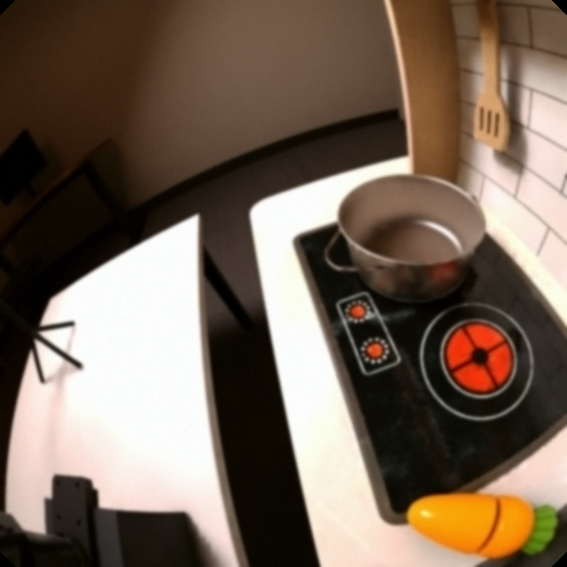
Input: What depth does the camera see the pot at (384, 221) at (meters)? A rough figure will do. Return JSON.
Output: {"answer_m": 0.26}
Input: How far into the scene is the wooden slotted spatula at (496, 118), counting from the camera (meters)? A rough figure will do. Return JSON.
Output: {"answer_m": 0.15}
Input: Depth of the orange carrot at (452, 530) from the viewer (meters)? A rough figure will do. Return JSON.
Output: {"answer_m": 0.07}
Input: The point at (510, 108) vs the point at (214, 251): is the first one nearer the camera? Return JSON.
Output: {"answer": true}
Input: Looking at this photo, what's the depth of the point at (306, 400) (meters)? A rough figure will do. Return JSON.
Output: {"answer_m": 0.18}
Input: Please identify which of the point at (293, 436) and the point at (275, 512) is nearest the camera. Return JSON.
Output: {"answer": "point at (293, 436)"}
Input: Give me the depth of the point at (398, 152). (in meters) A rough figure will do. Return JSON.
Output: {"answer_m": 1.51}
Input: Depth of the point at (322, 475) from the viewer (meters)? A rough figure will do. Return JSON.
Output: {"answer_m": 0.14}
